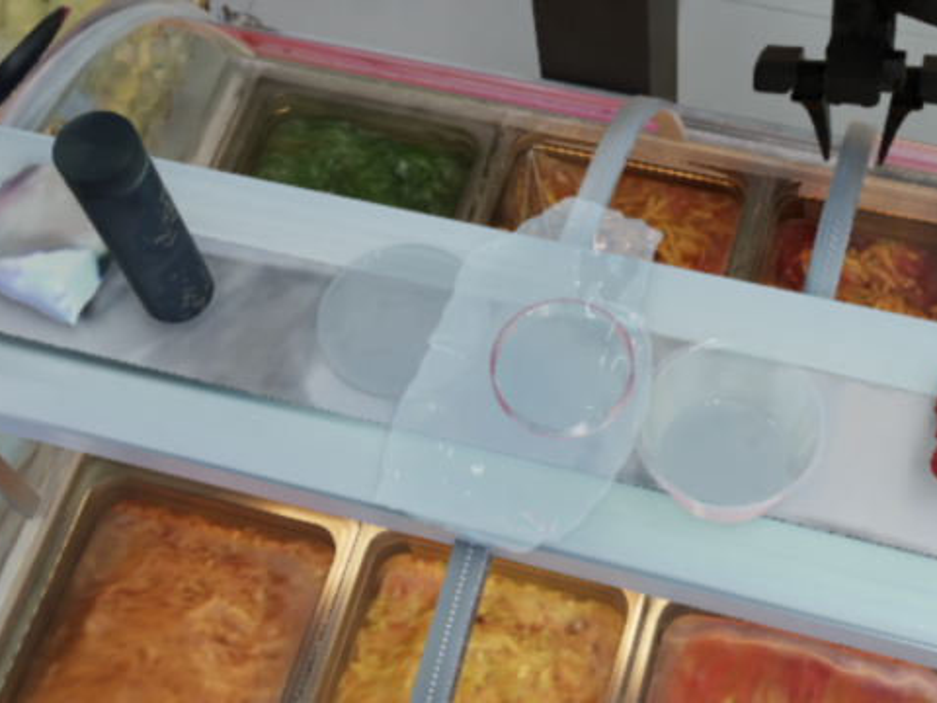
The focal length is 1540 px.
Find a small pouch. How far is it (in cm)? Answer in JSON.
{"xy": [4, 254], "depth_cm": 130.7}
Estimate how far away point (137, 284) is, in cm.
125.0
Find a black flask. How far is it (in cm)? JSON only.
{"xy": [133, 229], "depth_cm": 117.6}
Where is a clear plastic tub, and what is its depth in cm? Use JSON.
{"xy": [746, 413], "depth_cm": 122.8}
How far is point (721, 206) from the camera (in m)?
1.877
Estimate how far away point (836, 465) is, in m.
1.205
